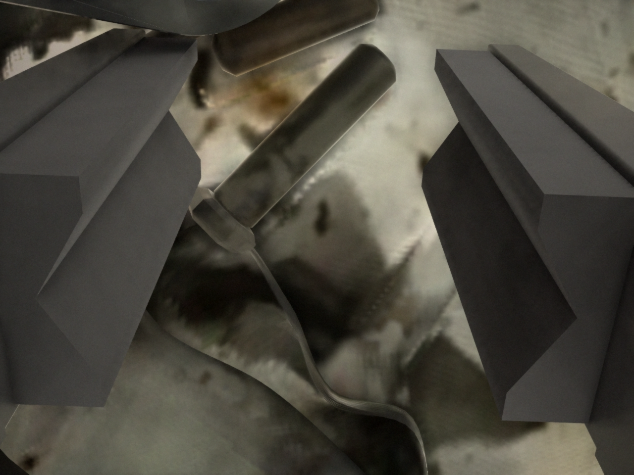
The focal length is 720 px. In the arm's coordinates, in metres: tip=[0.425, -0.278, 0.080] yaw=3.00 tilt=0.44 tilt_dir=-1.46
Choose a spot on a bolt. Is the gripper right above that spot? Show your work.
Bolt: pixel (343, 93)
Where the gripper would land: (324, 130)
Offset right in the image ~ 0.003 m
Offset up in the image ~ 0.007 m
Image right, in the arm's axes = (cos(yaw), sin(yaw)) = (cos(3.00), sin(3.00)) = (-0.990, 0.141)
Image up, in the arm's axes = (-sin(yaw), cos(yaw)) = (-0.141, -0.990)
Move = offset right * image right + offset up * image up = 0.003 * (-0.990, 0.141) + 0.007 * (-0.141, -0.990) = (-0.004, -0.007) m
Goal = tip + move = (0.425, -0.278) + (-0.004, -0.007) = (0.421, -0.285) m
Length of the move = sqrt((-0.004)**2 + (-0.007)**2) = 0.008 m
Lined up (within 0.02 m)? 0.008 < 0.02, so yes
